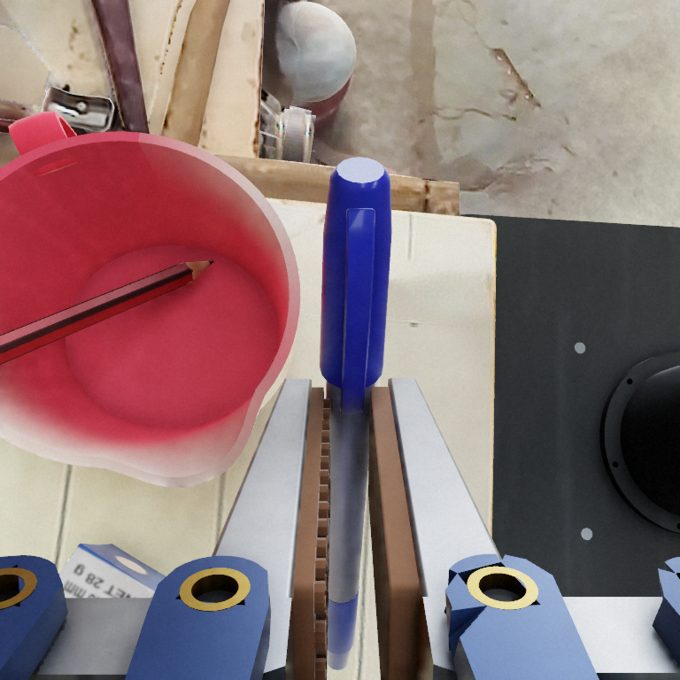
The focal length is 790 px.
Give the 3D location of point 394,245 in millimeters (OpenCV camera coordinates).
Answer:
(21, -37, 307)

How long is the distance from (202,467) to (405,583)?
141 mm

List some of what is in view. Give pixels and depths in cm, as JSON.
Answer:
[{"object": "red pencil", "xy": [56, 322], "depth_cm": 23.1}]

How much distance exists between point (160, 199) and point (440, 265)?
4.36 inches

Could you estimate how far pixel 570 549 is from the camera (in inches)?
31.80

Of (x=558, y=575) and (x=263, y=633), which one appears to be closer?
(x=263, y=633)

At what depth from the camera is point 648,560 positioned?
0.813 meters

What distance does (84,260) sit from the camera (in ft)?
0.908

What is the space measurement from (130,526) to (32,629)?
223 millimetres

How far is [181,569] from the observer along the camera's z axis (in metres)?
0.070

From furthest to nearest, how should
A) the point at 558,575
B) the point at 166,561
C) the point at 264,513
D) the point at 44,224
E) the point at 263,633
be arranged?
1. the point at 558,575
2. the point at 166,561
3. the point at 44,224
4. the point at 264,513
5. the point at 263,633

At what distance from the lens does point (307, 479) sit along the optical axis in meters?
0.097

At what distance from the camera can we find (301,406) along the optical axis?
0.381ft

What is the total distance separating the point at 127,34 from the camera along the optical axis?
0.400 m

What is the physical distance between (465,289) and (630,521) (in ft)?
1.997

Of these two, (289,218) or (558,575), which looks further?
(558,575)

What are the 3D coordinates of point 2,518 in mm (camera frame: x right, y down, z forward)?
(-116, 62, 273)

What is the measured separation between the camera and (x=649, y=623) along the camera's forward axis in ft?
0.230
